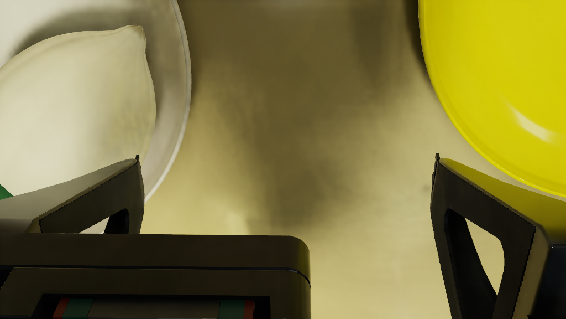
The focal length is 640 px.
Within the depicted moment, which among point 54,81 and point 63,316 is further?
point 54,81

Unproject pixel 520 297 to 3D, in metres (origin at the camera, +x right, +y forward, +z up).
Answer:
(0.045, 0.123, -0.026)

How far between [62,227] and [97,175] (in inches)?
1.30

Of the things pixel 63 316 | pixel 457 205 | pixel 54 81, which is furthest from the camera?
pixel 54 81

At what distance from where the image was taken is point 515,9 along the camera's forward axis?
27.4cm

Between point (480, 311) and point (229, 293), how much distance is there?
87 mm

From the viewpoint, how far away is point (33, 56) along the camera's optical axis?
240mm

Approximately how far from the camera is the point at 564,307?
11.7cm

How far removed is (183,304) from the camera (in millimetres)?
95

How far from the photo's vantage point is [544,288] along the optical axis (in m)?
0.12

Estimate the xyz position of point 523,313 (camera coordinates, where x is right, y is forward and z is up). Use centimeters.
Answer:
(4.5, 12.2, -2.9)

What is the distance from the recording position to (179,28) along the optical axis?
25.0cm

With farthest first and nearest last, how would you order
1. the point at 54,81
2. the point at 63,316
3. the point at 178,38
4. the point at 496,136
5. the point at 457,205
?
the point at 496,136, the point at 178,38, the point at 54,81, the point at 457,205, the point at 63,316

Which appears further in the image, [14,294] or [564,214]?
[564,214]

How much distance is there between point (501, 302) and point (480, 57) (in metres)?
0.17

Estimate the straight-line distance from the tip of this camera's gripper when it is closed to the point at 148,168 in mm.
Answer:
121

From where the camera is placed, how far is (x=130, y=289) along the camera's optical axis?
97 millimetres

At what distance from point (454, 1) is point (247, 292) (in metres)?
0.21

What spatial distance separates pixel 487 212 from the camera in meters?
0.14

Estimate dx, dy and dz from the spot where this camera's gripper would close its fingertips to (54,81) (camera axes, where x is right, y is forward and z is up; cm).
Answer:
(-8.3, 4.2, 3.3)

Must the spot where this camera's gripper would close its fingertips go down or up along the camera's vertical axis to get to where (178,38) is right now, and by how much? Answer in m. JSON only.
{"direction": "up", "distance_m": 0.054}

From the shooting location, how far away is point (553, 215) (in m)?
0.12

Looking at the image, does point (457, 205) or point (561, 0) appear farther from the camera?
point (561, 0)

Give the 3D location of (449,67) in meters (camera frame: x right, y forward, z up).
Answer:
(0.071, 0.276, 0.039)

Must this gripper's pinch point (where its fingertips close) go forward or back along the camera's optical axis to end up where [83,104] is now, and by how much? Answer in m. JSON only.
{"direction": "forward", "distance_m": 0.043}
